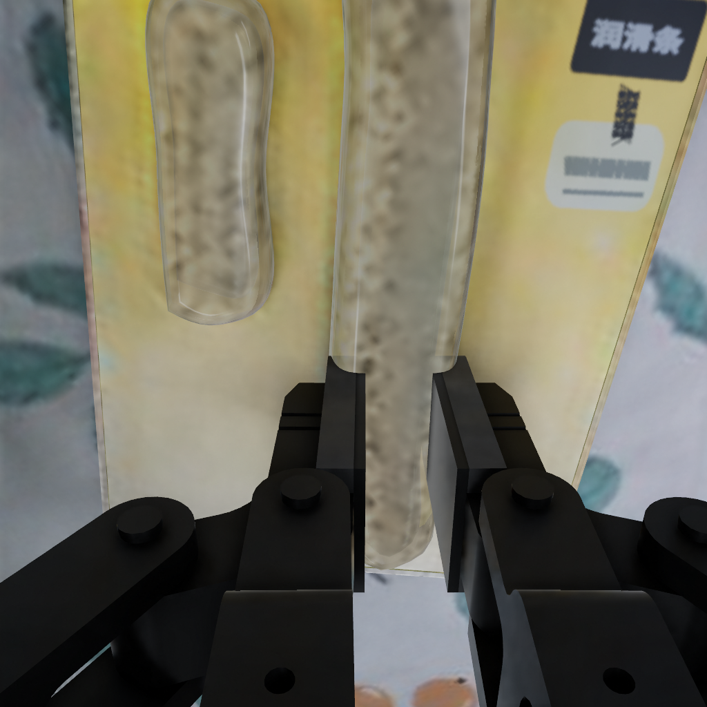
Question: Tell me how far into the scene the spot at pixel (24, 83) sits, measured from the camera. Use cm.
Answer: around 14.3 centimeters

Question: How far is the spot at pixel (665, 56) from where the picture was taken? Use cm.
Answer: around 10.6 centimeters

Question: How far is the spot at pixel (528, 484) from where the picture was taken? Use cm.
Answer: around 8.4 centimeters

Question: Based on this photo, what's the distance between the spot at pixel (528, 484) and the spot at pixel (94, 134)? Use cm.
Answer: around 8.6 centimeters

Question: From the spot at pixel (665, 56), how far is the spot at pixel (652, 595)? Use cm.
Answer: around 7.9 centimeters

Question: What distance is there between the spot at pixel (99, 581) and the spot at pixel (549, 182)? Use cm.
Answer: around 9.0 centimeters

Question: Would the spot at pixel (549, 182) be more than 7 centimeters from the camera in this shot?
Answer: yes

